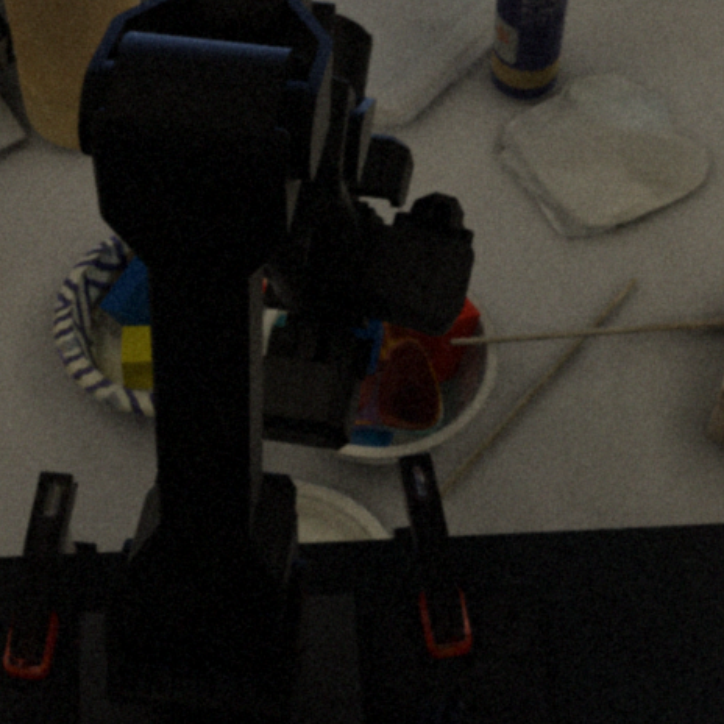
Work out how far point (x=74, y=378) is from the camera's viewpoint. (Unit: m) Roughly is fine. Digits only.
1.3
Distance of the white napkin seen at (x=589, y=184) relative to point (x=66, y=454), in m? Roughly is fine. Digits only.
0.4
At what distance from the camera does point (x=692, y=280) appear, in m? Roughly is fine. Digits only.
1.3
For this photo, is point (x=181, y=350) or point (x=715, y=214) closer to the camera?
point (x=181, y=350)
